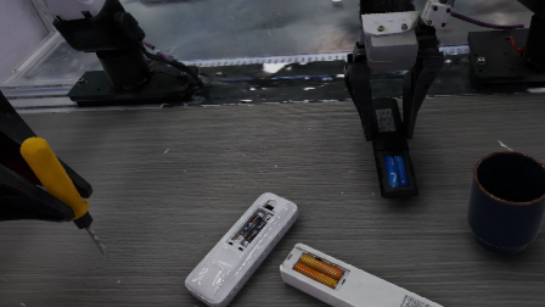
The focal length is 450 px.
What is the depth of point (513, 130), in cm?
54.6
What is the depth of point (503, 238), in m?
0.397
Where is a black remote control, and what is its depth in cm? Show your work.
Pixel: (388, 122)
Opposite edges: (373, 152), (407, 144)
Apparent span = sqrt((407 - 373)**2 + (152 - 144)**2) = 35 px
Real span ~ 3.9 cm
Depth = focal length * real span / apparent span = 450 * 3.9 / 35 = 50.1 cm
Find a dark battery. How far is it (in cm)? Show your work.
Pixel: (237, 239)
Opposite edges: (237, 242), (262, 213)
Apparent span = sqrt((262 - 237)**2 + (242 - 213)**2) = 38 px
Real span ~ 4.0 cm
Depth = focal length * real span / apparent span = 450 * 4.0 / 38 = 47.4 cm
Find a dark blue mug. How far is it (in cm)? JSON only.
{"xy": [501, 205], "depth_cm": 37.2}
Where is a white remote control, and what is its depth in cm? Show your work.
Pixel: (220, 279)
Opposite edges: (200, 299), (282, 197)
Apparent span = sqrt((282 - 200)**2 + (299 - 197)**2) = 131 px
Real span ~ 12.9 cm
Depth = focal length * real span / apparent span = 450 * 12.9 / 131 = 44.3 cm
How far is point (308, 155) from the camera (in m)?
0.562
